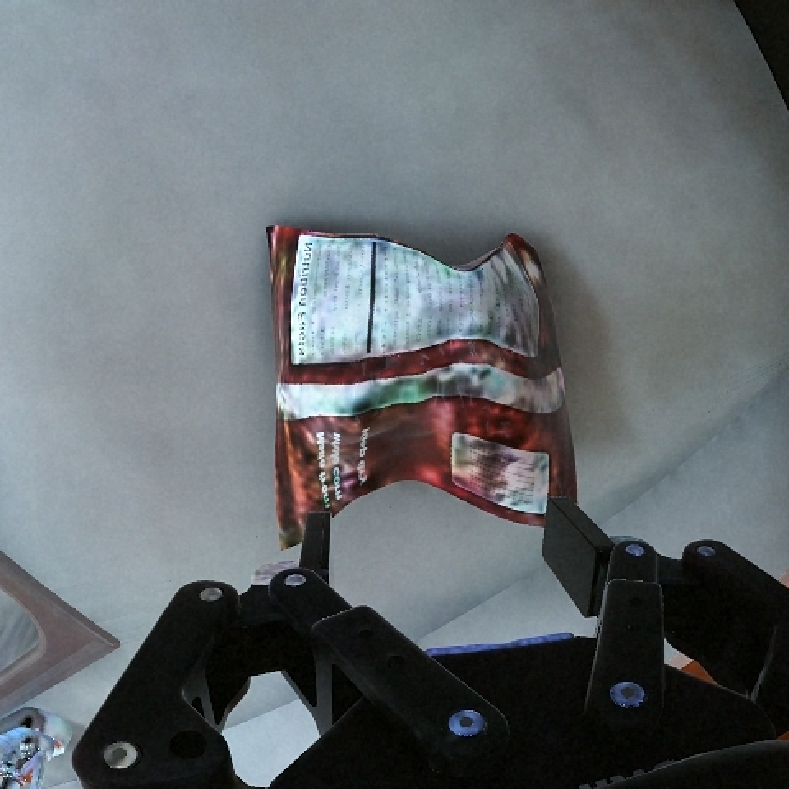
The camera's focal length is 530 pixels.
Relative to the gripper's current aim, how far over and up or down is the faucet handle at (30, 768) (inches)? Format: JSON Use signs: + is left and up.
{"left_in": 11.1, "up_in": -11.3}
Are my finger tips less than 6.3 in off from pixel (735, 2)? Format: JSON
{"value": false}
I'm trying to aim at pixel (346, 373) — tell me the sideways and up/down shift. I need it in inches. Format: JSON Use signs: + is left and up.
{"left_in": 1.2, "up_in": 1.8}
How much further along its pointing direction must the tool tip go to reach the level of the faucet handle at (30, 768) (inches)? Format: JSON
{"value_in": 3.5}
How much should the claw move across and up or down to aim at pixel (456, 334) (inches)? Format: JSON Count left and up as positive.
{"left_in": -0.2, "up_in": 2.3}
